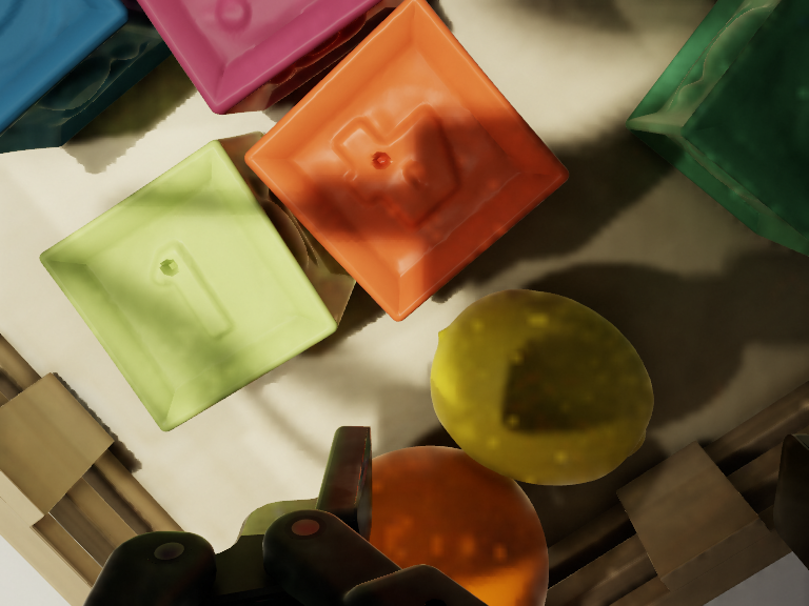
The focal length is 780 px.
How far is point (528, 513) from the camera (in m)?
0.211
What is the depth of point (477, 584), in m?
0.191
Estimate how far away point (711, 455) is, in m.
0.244
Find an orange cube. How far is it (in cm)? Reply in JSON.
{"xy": [445, 187], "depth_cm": 18.1}
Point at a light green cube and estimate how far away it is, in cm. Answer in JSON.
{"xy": [205, 326], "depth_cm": 19.0}
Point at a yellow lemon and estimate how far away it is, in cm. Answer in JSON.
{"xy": [571, 377], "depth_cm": 19.1}
